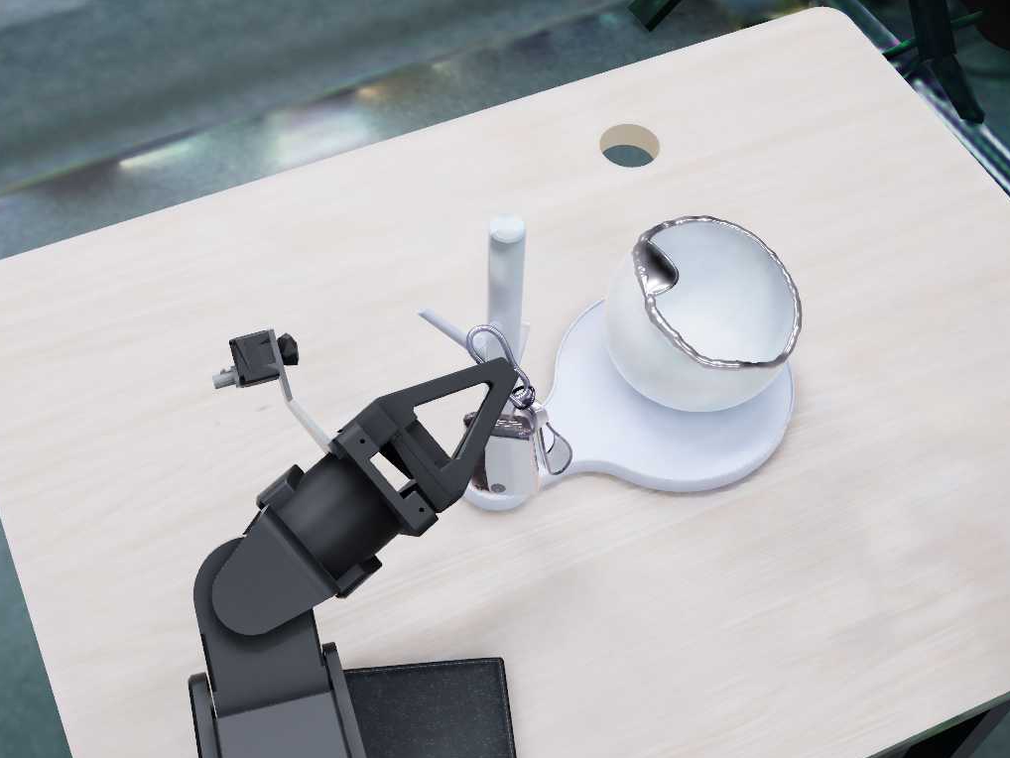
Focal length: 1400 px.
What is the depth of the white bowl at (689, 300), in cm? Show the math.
Real size ≈ 13.9 cm
Edge pixels: (651, 399), (751, 232)
Apparent size = √((751 − 651)² + (399 − 232)²) = 195 px
Depth = focal length × real size ÷ apparent size = 1400 × 13.9 ÷ 195 = 99.8 cm
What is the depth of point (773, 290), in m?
0.98
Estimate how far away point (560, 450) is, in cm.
84.6
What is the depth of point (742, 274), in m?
0.99
